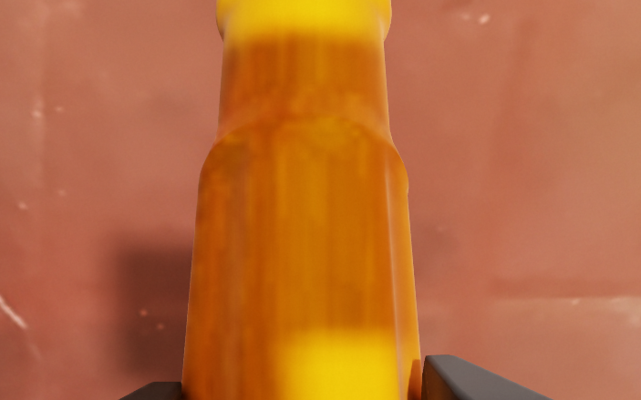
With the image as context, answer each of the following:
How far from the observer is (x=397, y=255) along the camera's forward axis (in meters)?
0.10

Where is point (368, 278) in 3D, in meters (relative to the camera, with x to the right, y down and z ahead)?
(0.004, 0.007, 0.089)

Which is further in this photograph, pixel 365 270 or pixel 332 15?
pixel 332 15

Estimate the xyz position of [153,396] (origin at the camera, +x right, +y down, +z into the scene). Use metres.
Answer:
(-0.013, 0.015, 0.082)

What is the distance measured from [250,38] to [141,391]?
4.2cm

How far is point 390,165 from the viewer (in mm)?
102

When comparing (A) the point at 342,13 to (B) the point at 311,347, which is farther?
(A) the point at 342,13

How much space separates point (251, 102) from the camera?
0.339 ft

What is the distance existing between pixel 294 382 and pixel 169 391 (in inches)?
0.41

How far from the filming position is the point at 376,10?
0.12m

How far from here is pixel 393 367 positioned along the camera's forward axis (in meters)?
0.09

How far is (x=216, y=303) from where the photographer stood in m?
0.09

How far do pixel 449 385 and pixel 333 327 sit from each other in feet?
0.05

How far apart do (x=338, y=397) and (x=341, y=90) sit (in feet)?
0.11

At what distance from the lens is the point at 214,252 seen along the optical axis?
9.6 cm

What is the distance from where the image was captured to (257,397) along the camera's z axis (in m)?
0.08

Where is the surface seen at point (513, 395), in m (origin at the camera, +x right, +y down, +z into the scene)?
(0.012, 0.013, 0.069)

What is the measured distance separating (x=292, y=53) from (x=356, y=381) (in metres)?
0.04

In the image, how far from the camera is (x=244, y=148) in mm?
99

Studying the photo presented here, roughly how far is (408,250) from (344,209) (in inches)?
0.42

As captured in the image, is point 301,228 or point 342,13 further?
point 342,13
